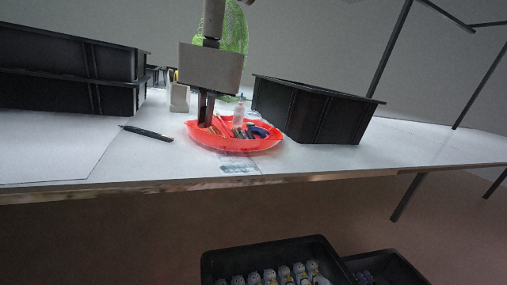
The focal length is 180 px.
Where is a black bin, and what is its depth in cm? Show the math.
Position in the image: (20, 55)
Edge pixels: (68, 75), (76, 35)
Size in pixels = √((76 − 68)² + (75 − 35)²) = 41 px
Real size ≈ 9.1 cm
Depth = focal length × real size ÷ size in pixels = 180 × 9.1 ÷ 41 = 40.0 cm
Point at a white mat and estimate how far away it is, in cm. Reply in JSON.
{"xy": [83, 142], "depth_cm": 33.0}
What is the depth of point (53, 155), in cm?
28.1
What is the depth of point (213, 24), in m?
0.357
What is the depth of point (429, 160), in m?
0.651
